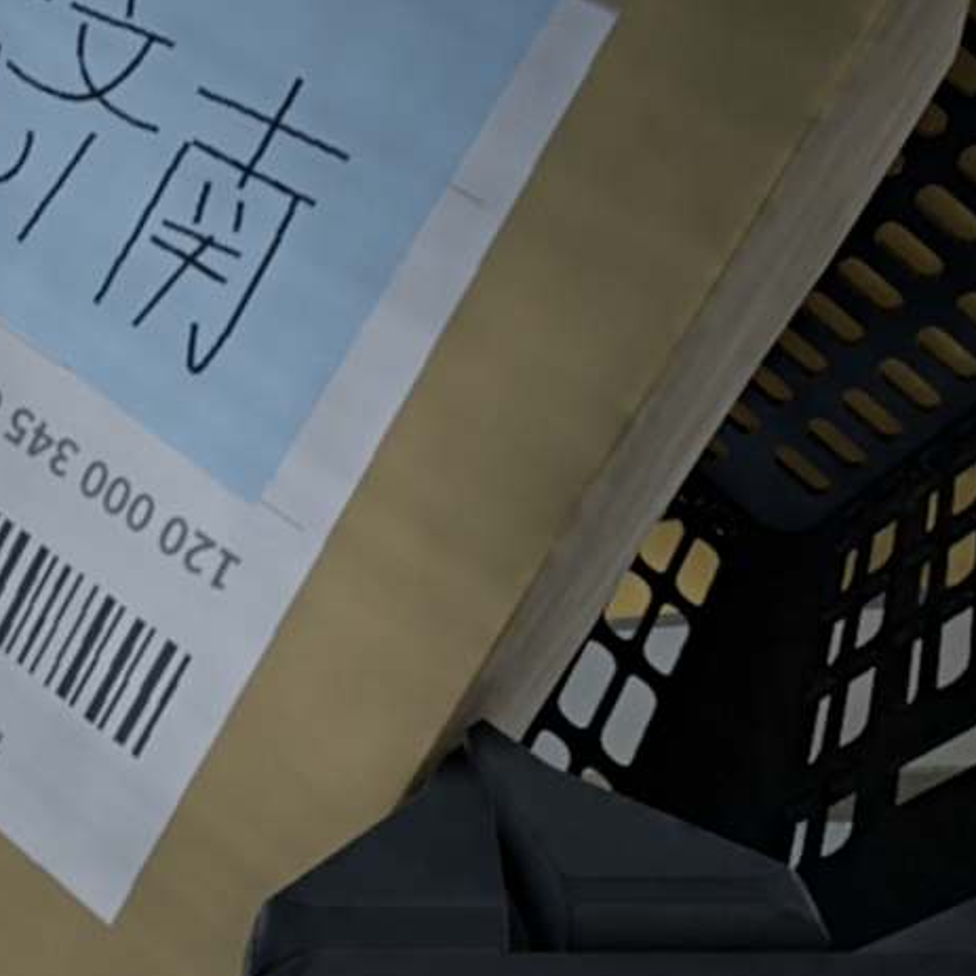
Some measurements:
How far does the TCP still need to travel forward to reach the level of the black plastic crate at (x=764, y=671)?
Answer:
28.0 centimeters.
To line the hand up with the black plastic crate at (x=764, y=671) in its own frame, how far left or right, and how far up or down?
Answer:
13.1 centimeters to the right, then 14.0 centimeters down.
